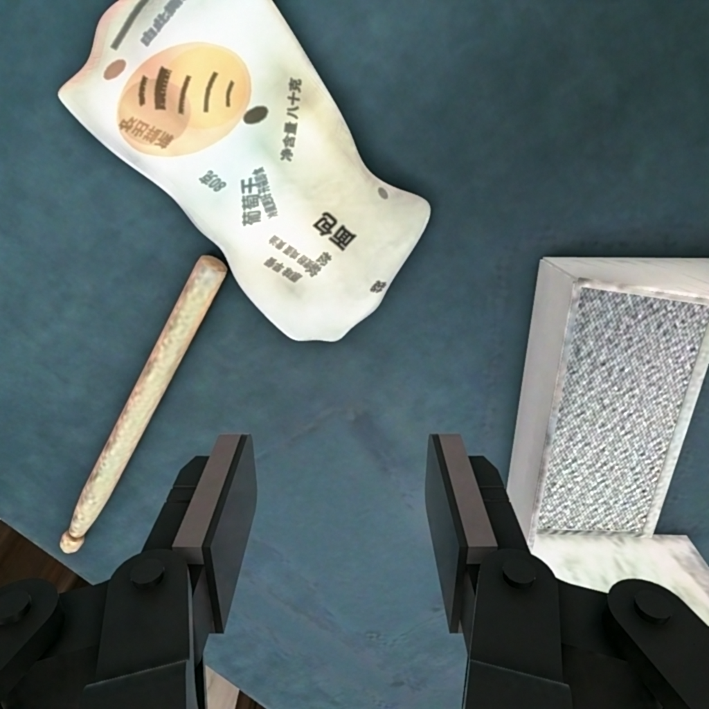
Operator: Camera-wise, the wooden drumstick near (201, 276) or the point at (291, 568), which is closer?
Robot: wooden drumstick near (201, 276)
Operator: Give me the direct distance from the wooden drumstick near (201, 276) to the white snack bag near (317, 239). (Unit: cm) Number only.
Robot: 6.5
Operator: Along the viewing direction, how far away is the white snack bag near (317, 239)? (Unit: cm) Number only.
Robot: 25.7
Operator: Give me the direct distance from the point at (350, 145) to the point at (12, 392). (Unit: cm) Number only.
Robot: 24.7
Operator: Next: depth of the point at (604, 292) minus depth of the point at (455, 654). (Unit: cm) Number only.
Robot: -13.9
